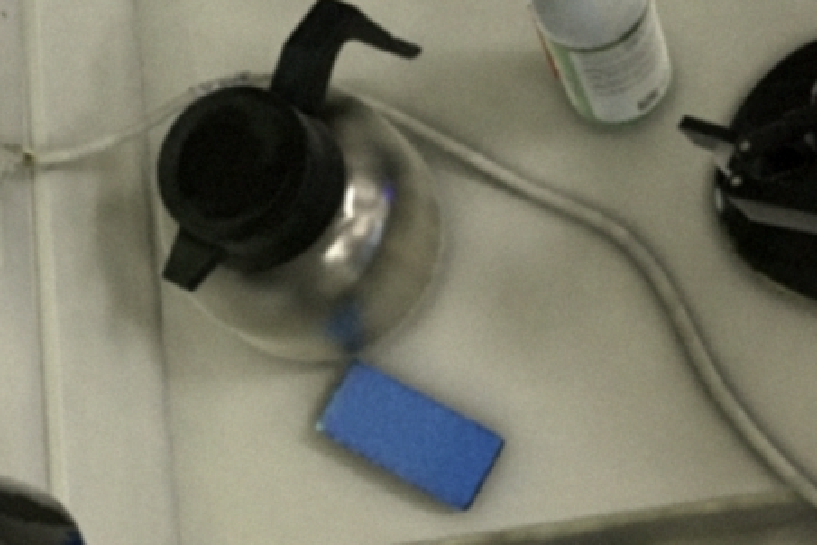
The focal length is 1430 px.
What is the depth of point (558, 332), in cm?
88.3
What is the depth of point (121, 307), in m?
0.921
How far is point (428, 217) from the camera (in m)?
0.875
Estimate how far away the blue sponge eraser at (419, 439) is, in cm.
88.3
